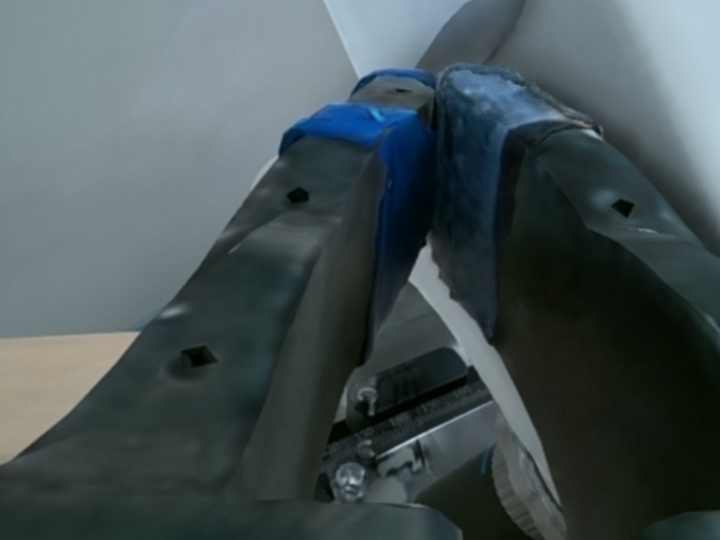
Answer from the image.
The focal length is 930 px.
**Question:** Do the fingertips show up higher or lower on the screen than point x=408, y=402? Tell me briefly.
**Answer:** The fingertips are higher in the frame.

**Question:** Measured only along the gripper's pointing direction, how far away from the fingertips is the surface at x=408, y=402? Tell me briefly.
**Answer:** Looks like 48 millimetres.

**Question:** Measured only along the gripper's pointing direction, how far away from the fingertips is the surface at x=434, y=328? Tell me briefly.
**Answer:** Looks like 81 millimetres.

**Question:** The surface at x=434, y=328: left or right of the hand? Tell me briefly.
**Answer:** Right, that's it.

